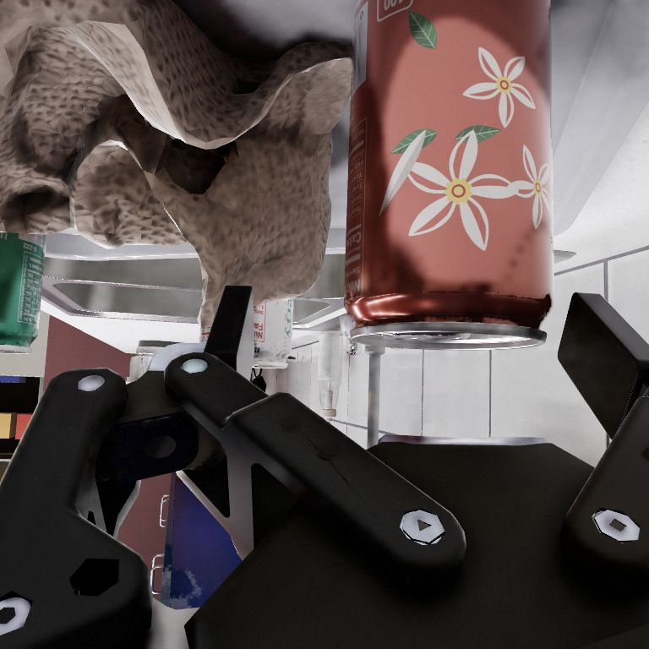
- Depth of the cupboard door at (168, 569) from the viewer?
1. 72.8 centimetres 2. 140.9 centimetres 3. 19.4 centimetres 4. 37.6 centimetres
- 2.
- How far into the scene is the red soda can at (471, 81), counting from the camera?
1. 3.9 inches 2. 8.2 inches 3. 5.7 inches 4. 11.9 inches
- 3.
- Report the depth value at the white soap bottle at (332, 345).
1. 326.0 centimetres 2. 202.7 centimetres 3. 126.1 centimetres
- 3.
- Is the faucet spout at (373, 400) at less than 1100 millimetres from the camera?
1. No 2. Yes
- 2.
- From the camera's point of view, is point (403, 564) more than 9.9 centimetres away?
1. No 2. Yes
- 1.
